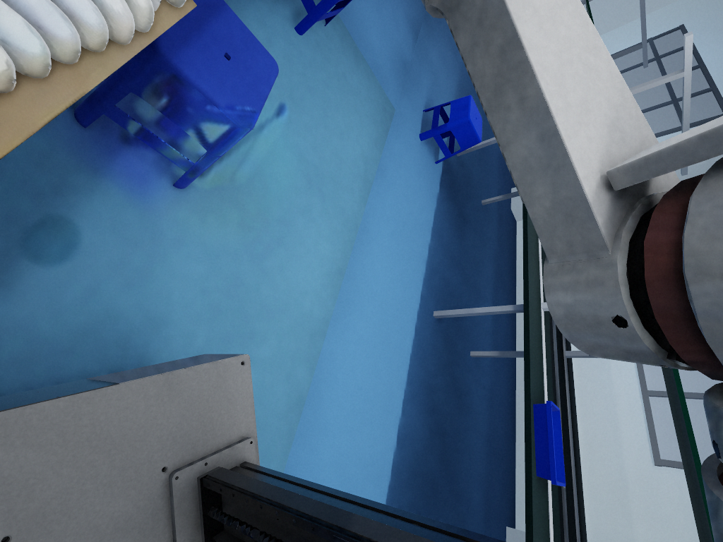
Figure out whether the blue plastic stool at (x=194, y=79) or the point at (x=22, y=432) is nearer the camera.
(A) the point at (x=22, y=432)
(B) the blue plastic stool at (x=194, y=79)
A

How far into the scene is the point at (x=26, y=432), counting from the camera?
(A) 0.534 metres
(B) 1.008 metres
A

Determine whether the point at (x=620, y=110) or the point at (x=718, y=313) is closer to the camera.
(A) the point at (x=718, y=313)
(B) the point at (x=620, y=110)
A

Could you work out the distance between the blue plastic stool at (x=194, y=79) and the point at (x=637, y=176)?
(A) 0.240 metres
(B) 0.477 metres
(C) 0.947 metres
(D) 1.879 metres
C

